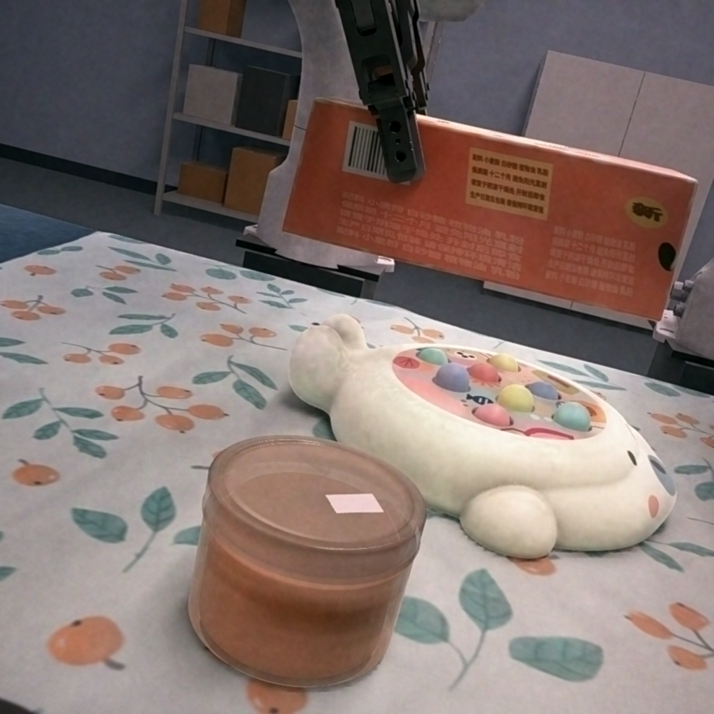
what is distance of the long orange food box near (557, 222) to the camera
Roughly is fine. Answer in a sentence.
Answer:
In this image, the depth of the long orange food box near (557, 222) is roughly 18 in.
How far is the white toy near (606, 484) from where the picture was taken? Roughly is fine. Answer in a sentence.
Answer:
The white toy near (606, 484) lies at roughly 18 in from the camera.
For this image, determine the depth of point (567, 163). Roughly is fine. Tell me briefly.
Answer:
The depth at point (567, 163) is 18 in.
